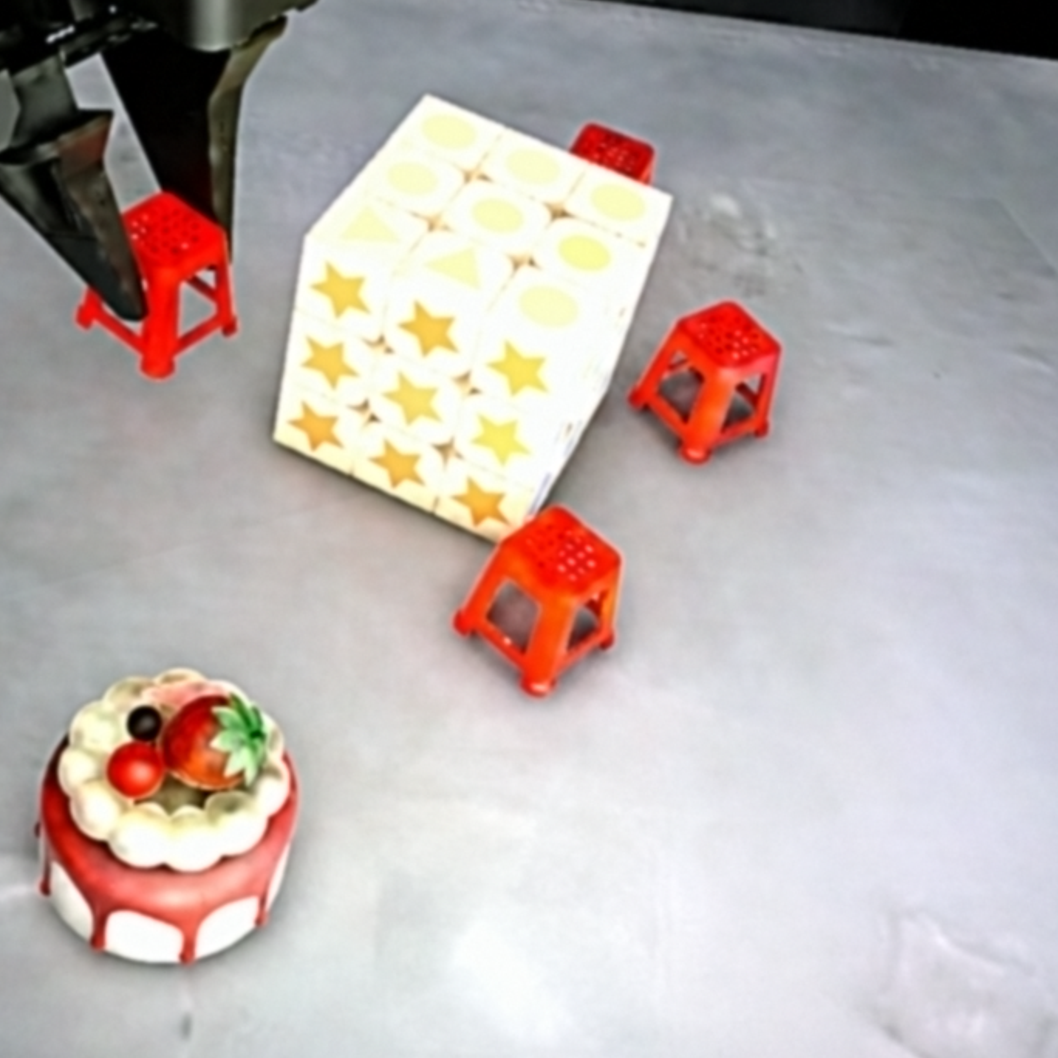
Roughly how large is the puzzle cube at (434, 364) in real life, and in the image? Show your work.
Real size ≈ 12.3 cm
Opposite edges: (382, 490), (529, 137)
Apparent size = sqrt((529 - 382)^2 + (490 - 137)^2) = 382 px
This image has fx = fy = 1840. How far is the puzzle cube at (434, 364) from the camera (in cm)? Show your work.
Distance from the camera = focal length * real size / apparent size = 1840 * 12.3 / 382 = 59.2 cm
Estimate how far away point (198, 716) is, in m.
0.449
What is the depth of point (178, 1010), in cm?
46.7
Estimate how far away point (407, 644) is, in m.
0.559
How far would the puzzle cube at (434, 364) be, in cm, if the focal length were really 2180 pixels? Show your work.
Distance from the camera = focal length * real size / apparent size = 2180 * 12.3 / 382 = 70.2 cm
